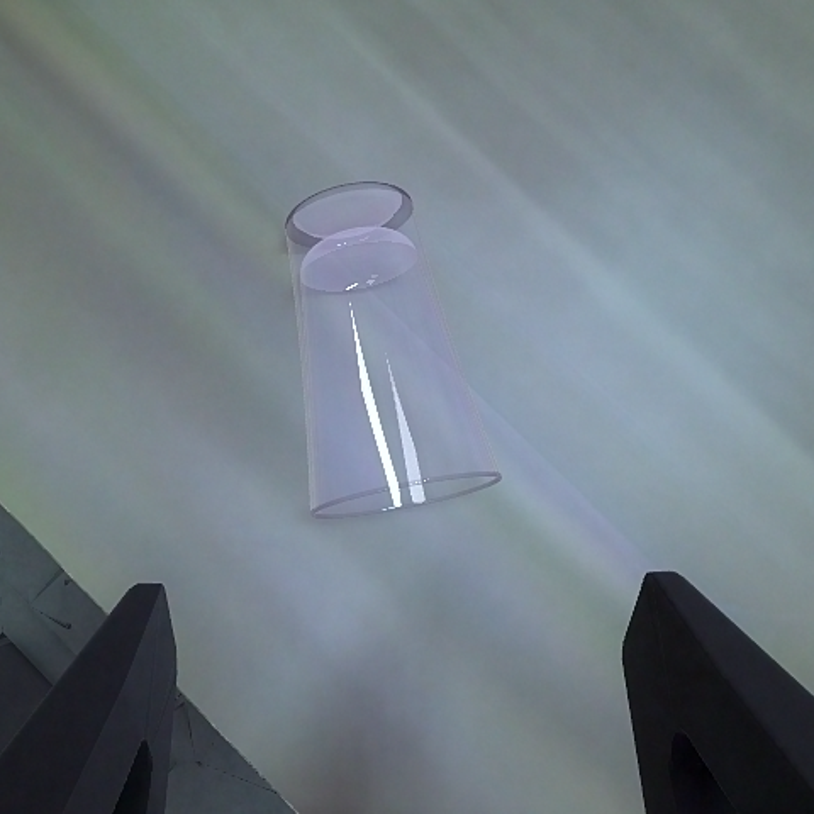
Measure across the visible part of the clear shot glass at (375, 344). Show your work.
Real size: about 6.1 cm
Edges: (344, 184), (408, 507)
Size in pixels = sqrt((408 - 344)^2 + (507 - 184)^2) = 329 px
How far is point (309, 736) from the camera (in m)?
0.165
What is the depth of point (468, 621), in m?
0.168
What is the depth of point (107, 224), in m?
0.177
